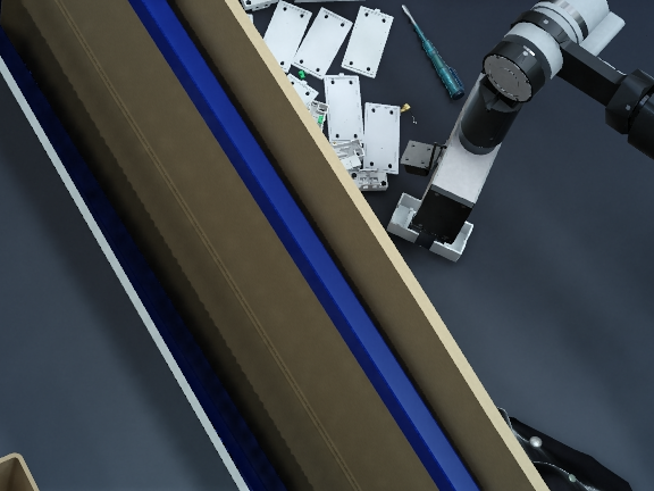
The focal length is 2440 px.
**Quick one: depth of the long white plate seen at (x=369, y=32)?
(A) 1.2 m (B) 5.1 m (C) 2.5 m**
(C)

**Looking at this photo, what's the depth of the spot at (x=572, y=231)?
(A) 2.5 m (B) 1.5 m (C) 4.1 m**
(A)

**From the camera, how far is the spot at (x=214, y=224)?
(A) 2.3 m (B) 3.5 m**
(A)

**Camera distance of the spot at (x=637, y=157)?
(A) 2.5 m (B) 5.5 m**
(A)

